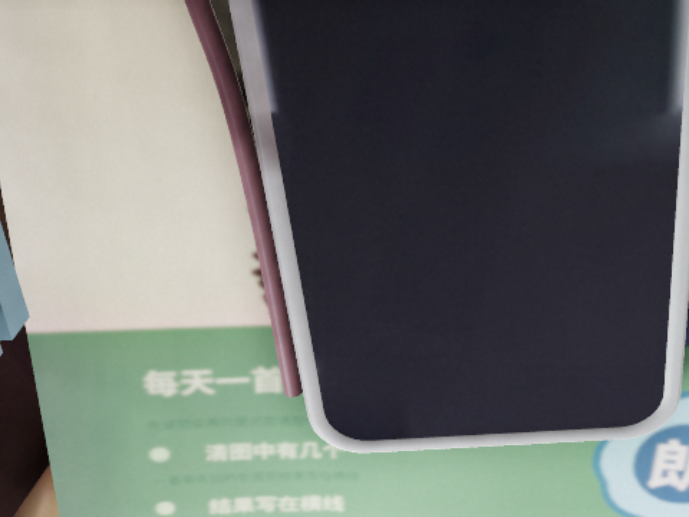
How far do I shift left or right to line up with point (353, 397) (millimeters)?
26 millimeters to the left
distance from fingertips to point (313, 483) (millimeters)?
about 169 millimeters
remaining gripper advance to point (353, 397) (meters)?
about 0.093 meters
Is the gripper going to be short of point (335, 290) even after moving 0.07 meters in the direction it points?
yes
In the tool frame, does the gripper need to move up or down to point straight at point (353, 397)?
down
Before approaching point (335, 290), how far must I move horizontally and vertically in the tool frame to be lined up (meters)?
0.028 meters to the left, 0.066 meters down
